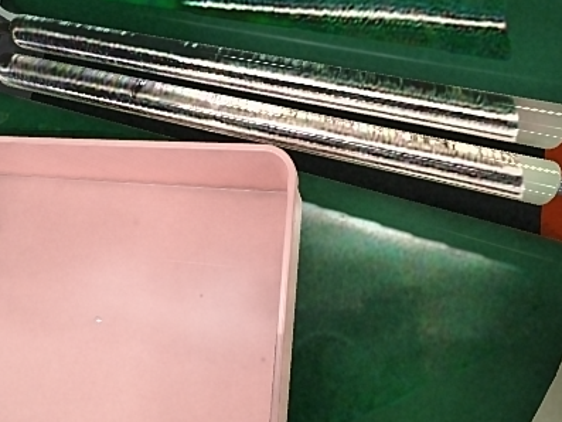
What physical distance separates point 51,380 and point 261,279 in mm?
178

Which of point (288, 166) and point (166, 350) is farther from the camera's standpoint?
point (166, 350)

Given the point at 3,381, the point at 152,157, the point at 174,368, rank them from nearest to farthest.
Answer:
the point at 152,157 → the point at 174,368 → the point at 3,381

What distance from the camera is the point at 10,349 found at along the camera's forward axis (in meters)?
0.28

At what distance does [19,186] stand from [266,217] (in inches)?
8.35

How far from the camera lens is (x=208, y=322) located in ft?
0.82

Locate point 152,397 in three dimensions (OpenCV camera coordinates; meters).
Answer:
(-0.091, 0.131, 0.256)

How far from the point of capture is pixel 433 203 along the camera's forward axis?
0.29 metres

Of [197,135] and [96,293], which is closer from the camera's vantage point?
[96,293]

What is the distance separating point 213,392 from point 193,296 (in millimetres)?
66

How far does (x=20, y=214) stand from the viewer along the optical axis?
285 mm

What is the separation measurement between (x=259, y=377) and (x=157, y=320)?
84mm

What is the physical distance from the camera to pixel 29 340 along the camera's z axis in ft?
0.91

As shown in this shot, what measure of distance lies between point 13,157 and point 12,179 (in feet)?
0.30

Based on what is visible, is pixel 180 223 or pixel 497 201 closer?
pixel 180 223

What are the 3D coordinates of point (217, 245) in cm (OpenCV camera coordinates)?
(-4.6, 2.4, 25.3)

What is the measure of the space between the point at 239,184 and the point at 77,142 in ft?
0.33

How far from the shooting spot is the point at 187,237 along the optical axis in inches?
10.13

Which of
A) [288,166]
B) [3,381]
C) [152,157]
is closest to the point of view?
[288,166]

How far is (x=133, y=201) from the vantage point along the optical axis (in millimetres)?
267

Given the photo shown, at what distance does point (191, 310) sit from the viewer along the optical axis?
0.832 ft

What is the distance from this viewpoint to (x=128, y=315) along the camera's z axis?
0.26 m

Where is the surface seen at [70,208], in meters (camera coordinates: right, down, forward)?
(-0.168, -0.003, 0.277)
